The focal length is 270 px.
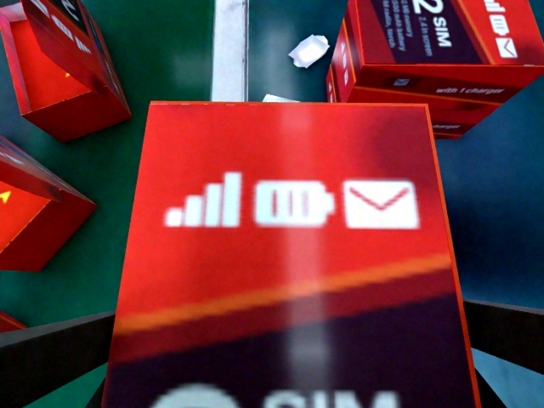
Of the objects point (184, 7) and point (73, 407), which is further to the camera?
point (184, 7)

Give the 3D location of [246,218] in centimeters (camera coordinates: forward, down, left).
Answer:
(6.8, 0.4, 0.7)

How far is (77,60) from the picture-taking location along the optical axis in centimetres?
22.6

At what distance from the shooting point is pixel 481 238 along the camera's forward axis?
0.269 metres

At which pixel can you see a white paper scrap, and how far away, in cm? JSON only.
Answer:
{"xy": [314, 48], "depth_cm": 32.7}

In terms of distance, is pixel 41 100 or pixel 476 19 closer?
pixel 476 19

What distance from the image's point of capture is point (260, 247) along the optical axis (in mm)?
65

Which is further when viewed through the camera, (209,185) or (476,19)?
(476,19)

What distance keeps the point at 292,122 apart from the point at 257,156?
0.047 feet

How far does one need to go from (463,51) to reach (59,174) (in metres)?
0.392

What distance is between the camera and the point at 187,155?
0.237ft

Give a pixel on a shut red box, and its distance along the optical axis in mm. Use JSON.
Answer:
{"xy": [450, 127], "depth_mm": 276}

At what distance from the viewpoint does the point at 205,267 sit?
2.52 inches

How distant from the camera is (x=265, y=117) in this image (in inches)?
2.98

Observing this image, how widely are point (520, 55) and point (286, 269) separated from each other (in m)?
0.260

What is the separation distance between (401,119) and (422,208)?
2.6cm

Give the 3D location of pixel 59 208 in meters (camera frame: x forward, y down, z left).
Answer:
(0.239, 0.004, 0.189)

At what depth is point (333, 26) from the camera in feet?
1.122

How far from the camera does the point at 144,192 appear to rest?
0.228ft
